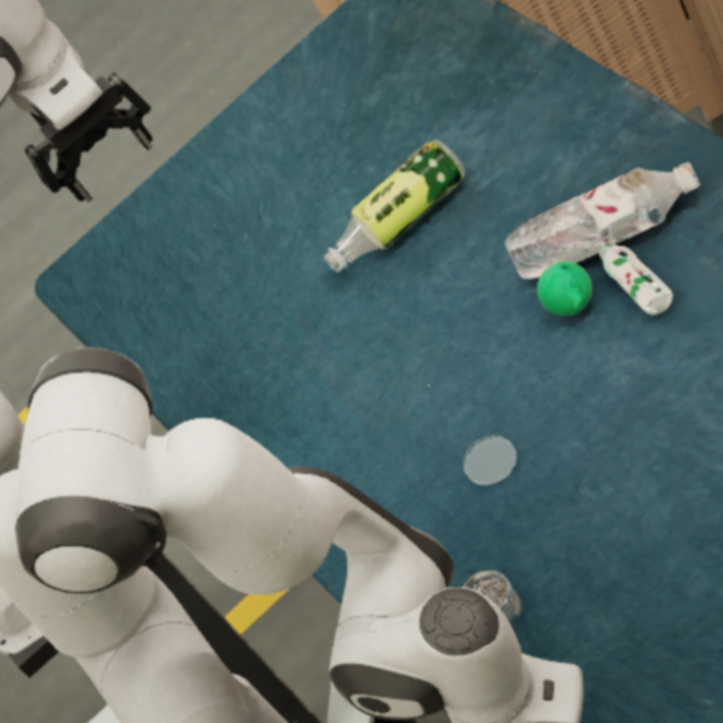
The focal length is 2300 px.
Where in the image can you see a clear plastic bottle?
[637, 187]

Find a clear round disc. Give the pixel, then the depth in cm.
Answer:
(482,455), 261.9 cm

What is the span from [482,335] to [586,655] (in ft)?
1.532

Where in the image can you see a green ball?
[562,298]

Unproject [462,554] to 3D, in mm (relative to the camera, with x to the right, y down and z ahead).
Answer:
(112, 215, 2553)

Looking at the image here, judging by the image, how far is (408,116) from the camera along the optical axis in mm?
2981

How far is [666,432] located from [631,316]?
17.4cm

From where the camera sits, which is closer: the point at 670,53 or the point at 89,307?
the point at 89,307

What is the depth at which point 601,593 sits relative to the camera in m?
2.451

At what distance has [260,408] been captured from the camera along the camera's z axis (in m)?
2.798

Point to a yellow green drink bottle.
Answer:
(418,183)

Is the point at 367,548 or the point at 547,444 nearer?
the point at 367,548

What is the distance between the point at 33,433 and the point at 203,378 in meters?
0.966

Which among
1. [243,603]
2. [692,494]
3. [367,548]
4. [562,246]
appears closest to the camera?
[367,548]

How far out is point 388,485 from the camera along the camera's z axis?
265.0 cm

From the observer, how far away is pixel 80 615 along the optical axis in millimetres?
2010

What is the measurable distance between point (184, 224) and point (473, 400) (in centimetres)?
56.3

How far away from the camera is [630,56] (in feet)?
11.841

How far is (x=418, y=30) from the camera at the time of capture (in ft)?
10.057

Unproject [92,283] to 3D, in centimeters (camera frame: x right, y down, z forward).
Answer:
(-35.6, -10.4, 304.3)

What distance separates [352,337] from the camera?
9.195 ft
